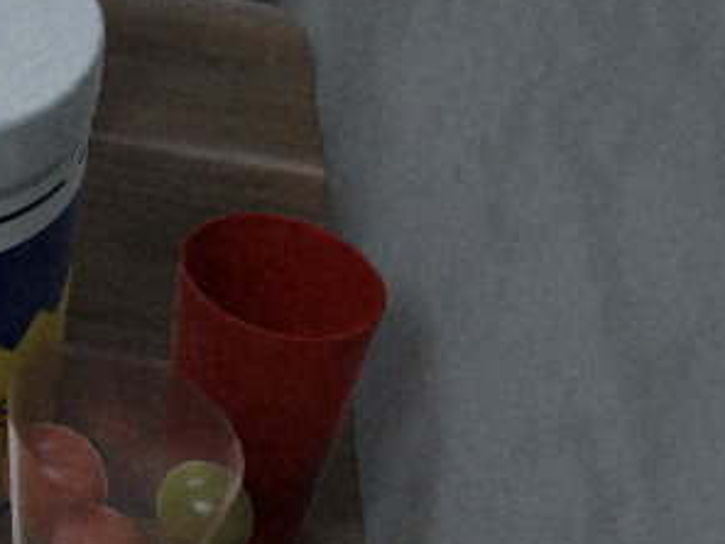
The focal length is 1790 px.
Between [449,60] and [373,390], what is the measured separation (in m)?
0.15

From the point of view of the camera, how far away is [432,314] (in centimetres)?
69.2

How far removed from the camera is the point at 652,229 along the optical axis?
47.8cm

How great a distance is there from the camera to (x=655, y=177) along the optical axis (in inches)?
18.98

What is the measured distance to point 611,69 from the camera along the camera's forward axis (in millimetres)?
531

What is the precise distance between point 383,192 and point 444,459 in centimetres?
20.2

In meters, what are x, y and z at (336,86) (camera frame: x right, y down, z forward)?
(-0.014, -0.099, 0.965)

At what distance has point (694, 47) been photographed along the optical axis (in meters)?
0.47

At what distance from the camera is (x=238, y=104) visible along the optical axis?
3.213ft

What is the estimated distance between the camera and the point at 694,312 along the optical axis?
441mm

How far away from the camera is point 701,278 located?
0.44 meters

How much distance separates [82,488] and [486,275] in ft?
0.53

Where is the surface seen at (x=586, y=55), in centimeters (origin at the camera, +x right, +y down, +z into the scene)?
(6.8, -6.6, 55.6)

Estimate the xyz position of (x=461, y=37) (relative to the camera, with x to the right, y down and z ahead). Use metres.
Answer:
(0.039, -0.093, 0.716)

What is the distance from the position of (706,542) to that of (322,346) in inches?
9.10

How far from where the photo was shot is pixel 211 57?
1010 mm
